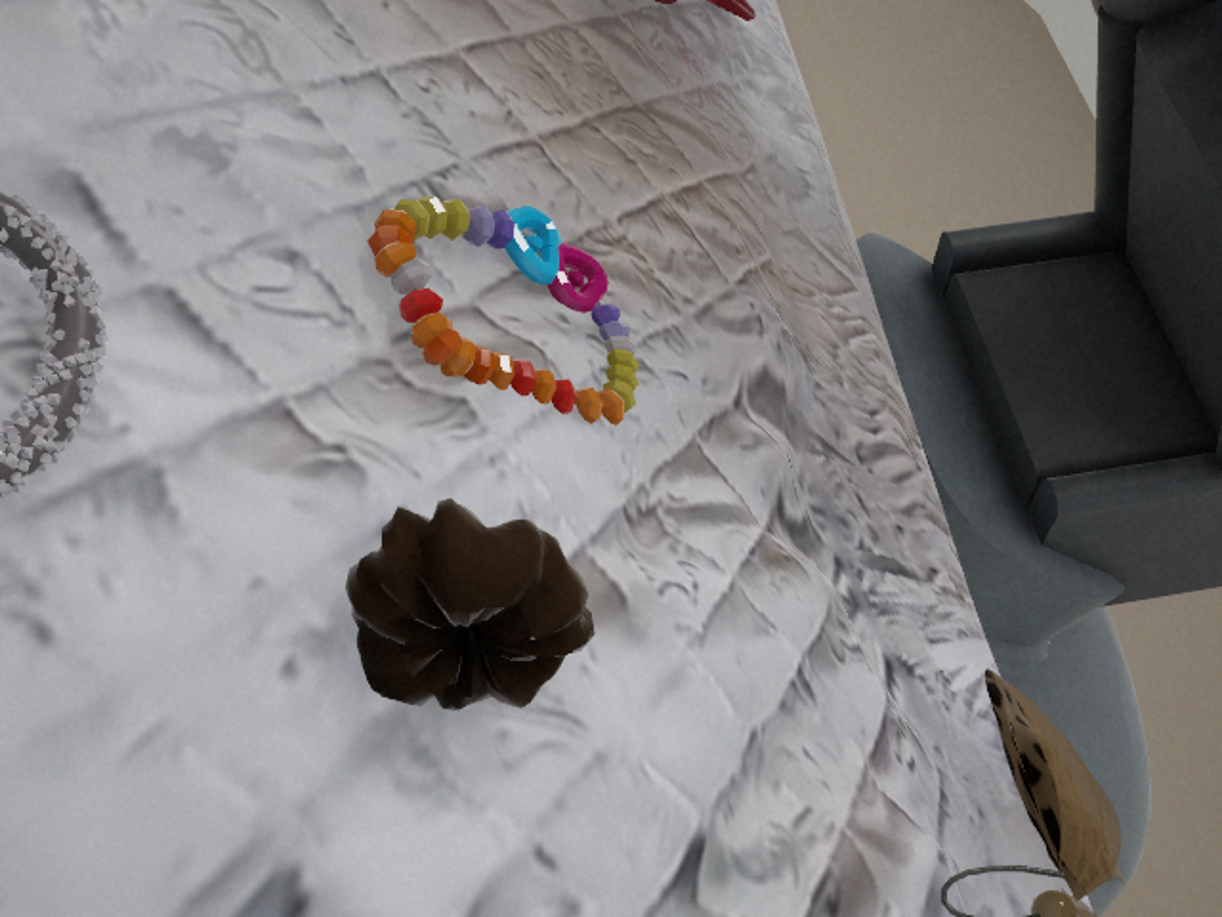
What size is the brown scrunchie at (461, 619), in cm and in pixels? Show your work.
Real span: about 4.0 cm
Edge pixels: (357, 623), (586, 587)
Span in the image = sqrt((586 - 357)^2 + (623 - 587)^2) = 232 px
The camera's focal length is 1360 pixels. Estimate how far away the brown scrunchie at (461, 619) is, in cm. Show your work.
Depth = focal length * real span / span in the image = 1360 * 4.0 / 232 = 23.4 cm
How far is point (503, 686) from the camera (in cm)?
23.9
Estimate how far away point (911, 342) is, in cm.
78.9
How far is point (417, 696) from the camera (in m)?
0.237
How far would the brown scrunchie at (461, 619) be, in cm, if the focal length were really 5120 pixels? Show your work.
Depth = focal length * real span / span in the image = 5120 * 4.0 / 232 = 88.3 cm
